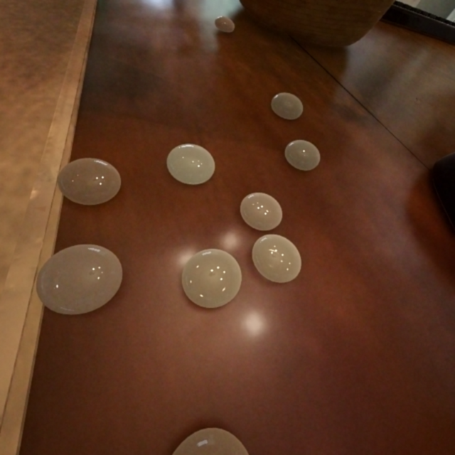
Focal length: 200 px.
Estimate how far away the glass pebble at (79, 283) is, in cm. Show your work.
Physical size ≈ 1.9 cm
Opposite edges: (79, 244), (79, 314)
Size in pixels = 314 - 244 = 70 px
Distance from the camera = focal length * physical size / size in pixels = 200 * 1.9 / 70 = 5.4 cm
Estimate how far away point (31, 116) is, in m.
0.09
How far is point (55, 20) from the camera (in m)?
0.13
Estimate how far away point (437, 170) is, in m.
0.13
